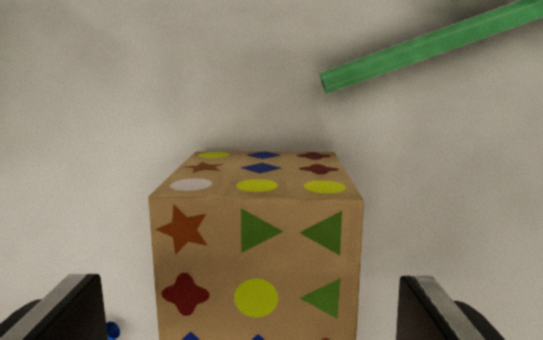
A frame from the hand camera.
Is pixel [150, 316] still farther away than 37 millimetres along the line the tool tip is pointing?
yes
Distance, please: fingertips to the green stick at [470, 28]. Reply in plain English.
I estimate 107 millimetres.
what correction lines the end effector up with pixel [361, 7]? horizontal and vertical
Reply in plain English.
It needs 36 millimetres right and 80 millimetres up.
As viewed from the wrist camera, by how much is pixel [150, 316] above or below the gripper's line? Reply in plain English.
Offset is 43 millimetres down.
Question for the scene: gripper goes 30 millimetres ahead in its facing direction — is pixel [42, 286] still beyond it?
yes
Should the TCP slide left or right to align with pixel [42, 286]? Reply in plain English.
Hmm, left.
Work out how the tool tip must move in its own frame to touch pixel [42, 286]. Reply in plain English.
Move the gripper 91 millimetres left, 29 millimetres down and 53 millimetres forward.
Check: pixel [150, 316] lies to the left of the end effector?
yes
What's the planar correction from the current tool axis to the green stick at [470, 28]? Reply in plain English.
You'd move 70 millimetres right and 72 millimetres up.
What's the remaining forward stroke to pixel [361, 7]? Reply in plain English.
Pixel [361, 7]: 49 millimetres.
